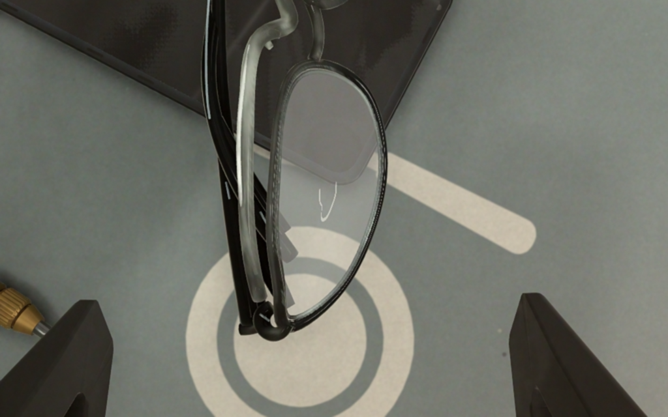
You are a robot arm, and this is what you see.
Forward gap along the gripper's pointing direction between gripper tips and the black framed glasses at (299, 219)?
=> Approximately 3.7 cm
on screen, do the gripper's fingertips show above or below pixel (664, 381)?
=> Above
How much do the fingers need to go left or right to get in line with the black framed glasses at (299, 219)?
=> Left 0.3 cm
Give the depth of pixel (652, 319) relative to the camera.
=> Approximately 22.8 cm
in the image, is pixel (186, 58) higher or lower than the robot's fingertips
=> Higher
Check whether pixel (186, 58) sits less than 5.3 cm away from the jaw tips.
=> No
